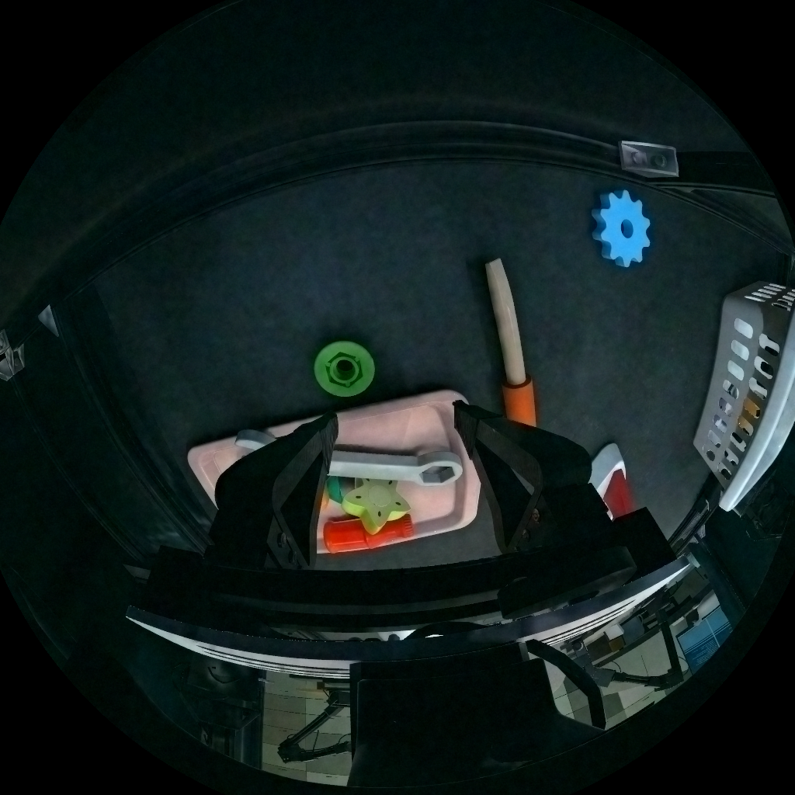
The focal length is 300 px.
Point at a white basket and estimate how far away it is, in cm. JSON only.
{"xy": [729, 346], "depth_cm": 17.1}
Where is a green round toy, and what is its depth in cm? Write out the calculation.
Pixel: (331, 378)
Edges: (313, 368), (374, 368)
Size in pixels = 374 - 313 = 61 px
Real size ≈ 3.5 cm
Distance from the camera = focal length × real size / size in pixels = 300 × 3.5 / 61 = 17.2 cm
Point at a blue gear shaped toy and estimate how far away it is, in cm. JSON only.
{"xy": [623, 243], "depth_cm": 13.8}
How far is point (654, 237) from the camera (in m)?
0.143
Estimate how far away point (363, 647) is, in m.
0.034
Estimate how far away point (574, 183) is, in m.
0.128
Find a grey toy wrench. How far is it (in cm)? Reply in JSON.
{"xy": [380, 469], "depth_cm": 19.8}
